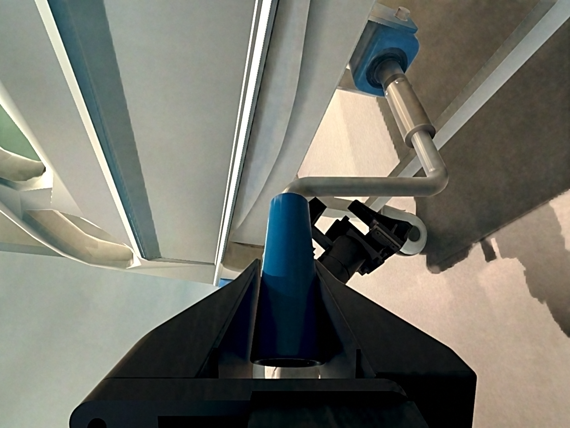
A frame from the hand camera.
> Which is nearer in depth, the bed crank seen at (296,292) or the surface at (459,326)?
the bed crank seen at (296,292)
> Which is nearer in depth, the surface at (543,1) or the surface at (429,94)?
the surface at (543,1)
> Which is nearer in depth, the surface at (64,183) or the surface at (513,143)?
the surface at (64,183)
